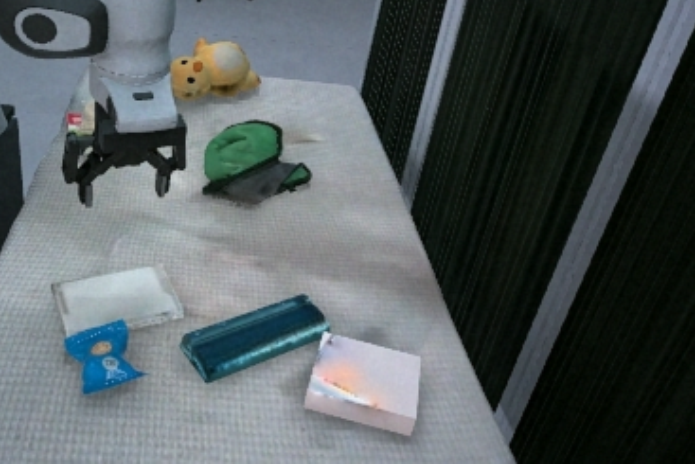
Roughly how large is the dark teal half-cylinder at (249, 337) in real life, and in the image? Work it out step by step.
True span ≈ 17.5 cm
Endpoints: (189, 361), (319, 310)
Span in pixels = √((319 − 189)² + (361 − 310)²) = 140 px
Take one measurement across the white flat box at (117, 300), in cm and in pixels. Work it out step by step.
True span ≈ 14.1 cm
Endpoints: (59, 312), (174, 290)
Span in pixels = √((174 − 59)² + (312 − 290)²) = 117 px
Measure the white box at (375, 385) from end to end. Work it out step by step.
True span ≈ 12.2 cm
Endpoints: (312, 369), (418, 397)
Span in pixels = √((418 − 312)² + (397 − 369)²) = 110 px
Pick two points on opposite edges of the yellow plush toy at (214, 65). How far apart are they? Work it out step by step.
True span ≈ 10.7 cm
Endpoints: (212, 43), (217, 96)
Span in pixels = √((217 − 212)² + (96 − 43)²) = 53 px
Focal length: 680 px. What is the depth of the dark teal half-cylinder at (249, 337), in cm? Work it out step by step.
Distance = focal length × true span / span in pixels = 680 × 17.5 / 140 = 85.0 cm
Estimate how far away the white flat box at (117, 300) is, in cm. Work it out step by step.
Distance = focal length × true span / span in pixels = 680 × 14.1 / 117 = 81.9 cm
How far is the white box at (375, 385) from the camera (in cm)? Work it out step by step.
Distance = focal length × true span / span in pixels = 680 × 12.2 / 110 = 75.4 cm
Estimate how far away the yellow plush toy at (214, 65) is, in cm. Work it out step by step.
Distance = focal length × true span / span in pixels = 680 × 10.7 / 53 = 137.3 cm
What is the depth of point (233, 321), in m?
0.825
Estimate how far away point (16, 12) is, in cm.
63.7
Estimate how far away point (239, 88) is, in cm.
142.0
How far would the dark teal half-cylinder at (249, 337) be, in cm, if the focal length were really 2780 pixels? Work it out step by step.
Distance = focal length × true span / span in pixels = 2780 × 17.5 / 140 = 347.5 cm
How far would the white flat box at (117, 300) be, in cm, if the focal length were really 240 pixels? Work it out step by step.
Distance = focal length × true span / span in pixels = 240 × 14.1 / 117 = 28.9 cm
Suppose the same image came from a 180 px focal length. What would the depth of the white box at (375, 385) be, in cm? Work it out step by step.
Distance = focal length × true span / span in pixels = 180 × 12.2 / 110 = 20.0 cm
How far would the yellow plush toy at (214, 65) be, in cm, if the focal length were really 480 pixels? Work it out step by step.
Distance = focal length × true span / span in pixels = 480 × 10.7 / 53 = 96.9 cm
